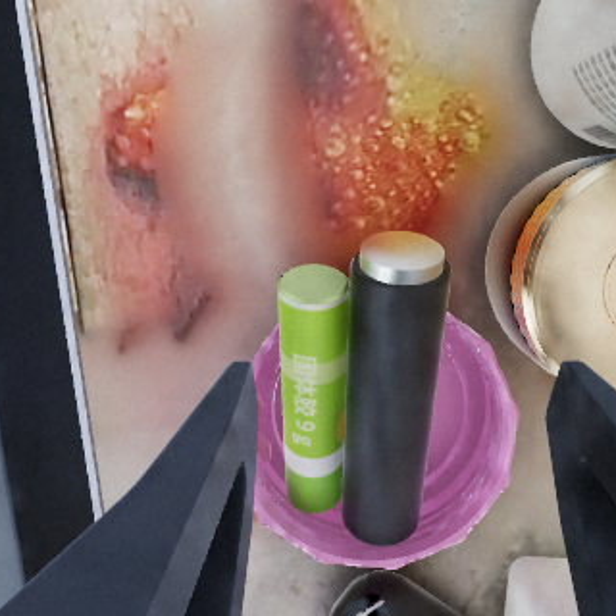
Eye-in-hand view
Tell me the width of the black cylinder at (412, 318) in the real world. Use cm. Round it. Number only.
2

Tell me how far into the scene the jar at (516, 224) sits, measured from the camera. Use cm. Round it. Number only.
15

